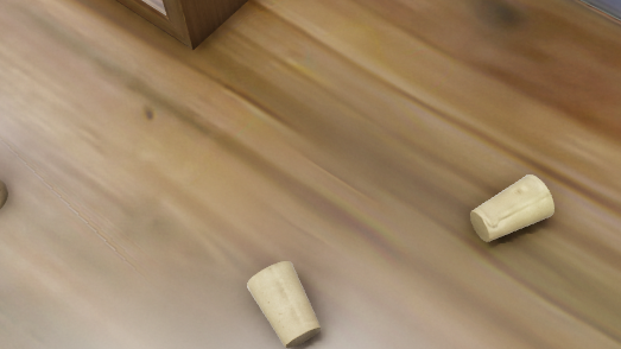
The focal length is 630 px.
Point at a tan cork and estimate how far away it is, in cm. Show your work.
Position in the image: (277, 280)
Edges: (265, 268), (302, 341)
Size in pixels = √((302 − 265)² + (341 − 268)²) = 82 px
Actual size ≈ 3.4 cm
Depth = focal length × actual size ÷ size in pixels = 630 × 3.4 ÷ 82 = 26.1 cm
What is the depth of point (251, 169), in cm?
29.6
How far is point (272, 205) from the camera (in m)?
0.29
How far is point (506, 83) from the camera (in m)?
0.32
